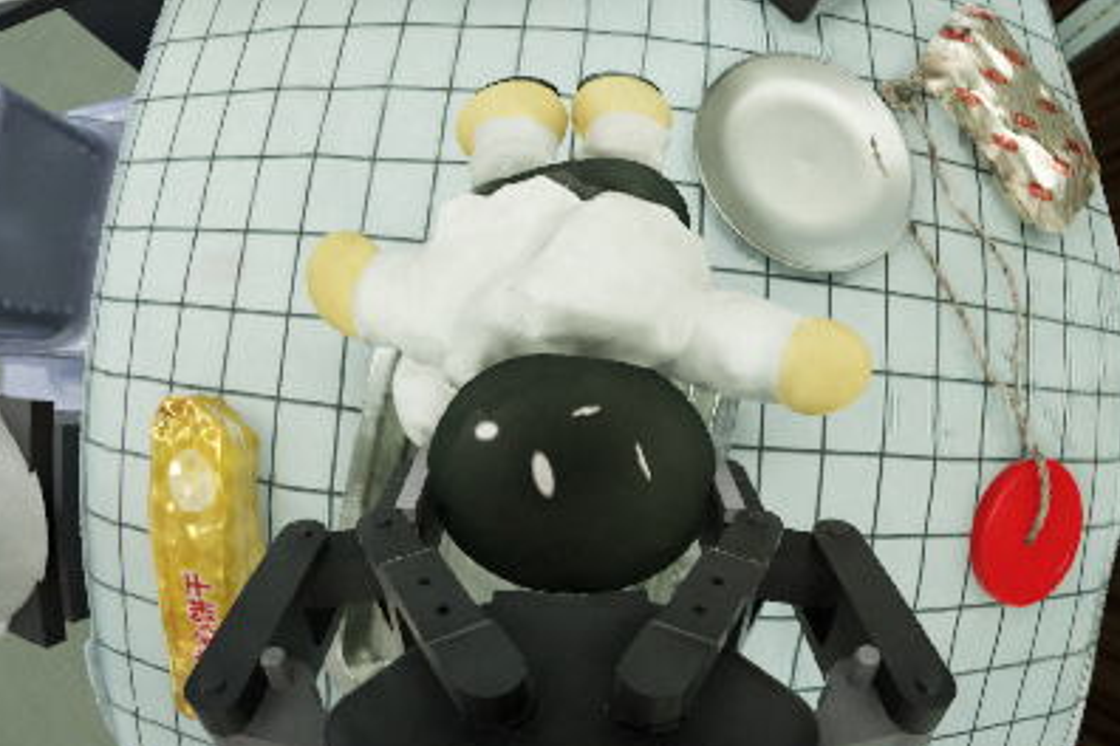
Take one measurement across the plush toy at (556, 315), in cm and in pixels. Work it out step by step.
Physical span ≈ 10.4 cm
Endpoints: (458, 195), (709, 503)
Apparent span = sqrt((709 - 458)^2 + (503 - 195)^2) = 397 px
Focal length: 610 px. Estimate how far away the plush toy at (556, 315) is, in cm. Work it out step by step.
Depth = focal length * physical span / apparent span = 610 * 10.4 / 397 = 16.0 cm
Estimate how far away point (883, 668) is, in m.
0.089
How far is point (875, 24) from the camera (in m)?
0.321
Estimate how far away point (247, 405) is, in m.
0.302
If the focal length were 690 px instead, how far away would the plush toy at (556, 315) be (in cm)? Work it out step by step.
Depth = focal length * physical span / apparent span = 690 * 10.4 / 397 = 18.1 cm
